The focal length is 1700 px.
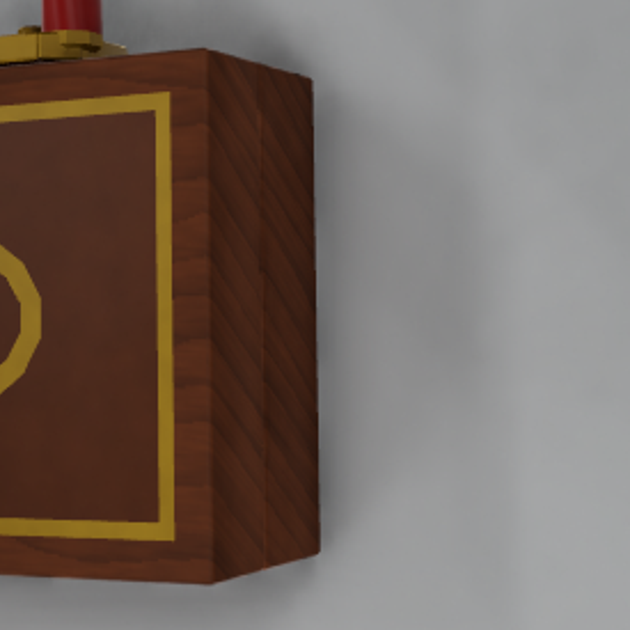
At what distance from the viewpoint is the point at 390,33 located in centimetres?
21.8

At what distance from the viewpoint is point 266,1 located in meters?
0.226

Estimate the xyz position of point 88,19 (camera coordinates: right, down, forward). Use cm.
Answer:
(-2.8, -3.6, 21.0)

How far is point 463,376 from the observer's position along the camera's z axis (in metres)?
0.213

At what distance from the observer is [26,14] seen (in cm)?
24.3

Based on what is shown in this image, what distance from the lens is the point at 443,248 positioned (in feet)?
0.703

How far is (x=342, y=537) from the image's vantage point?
0.221 meters

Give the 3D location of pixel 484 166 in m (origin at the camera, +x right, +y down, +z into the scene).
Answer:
(0.021, -0.019, 0.212)

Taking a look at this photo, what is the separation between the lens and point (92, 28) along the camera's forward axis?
0.211 m

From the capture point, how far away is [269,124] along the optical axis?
21.0 cm

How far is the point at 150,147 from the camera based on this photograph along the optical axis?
20.0 centimetres

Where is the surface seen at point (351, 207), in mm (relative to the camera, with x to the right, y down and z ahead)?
(5, -14, 220)
